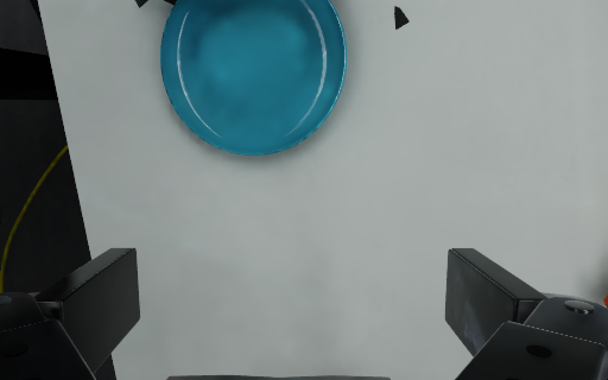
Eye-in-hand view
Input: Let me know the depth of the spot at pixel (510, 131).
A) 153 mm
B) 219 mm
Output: B
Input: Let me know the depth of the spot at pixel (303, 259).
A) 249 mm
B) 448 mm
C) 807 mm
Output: A
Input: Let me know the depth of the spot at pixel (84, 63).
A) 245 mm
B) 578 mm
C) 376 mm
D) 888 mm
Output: A
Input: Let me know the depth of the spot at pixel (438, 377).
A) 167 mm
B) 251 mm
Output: B
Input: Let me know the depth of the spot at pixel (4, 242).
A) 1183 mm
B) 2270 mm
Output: A
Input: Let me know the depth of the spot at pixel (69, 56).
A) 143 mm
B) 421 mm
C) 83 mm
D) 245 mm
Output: D
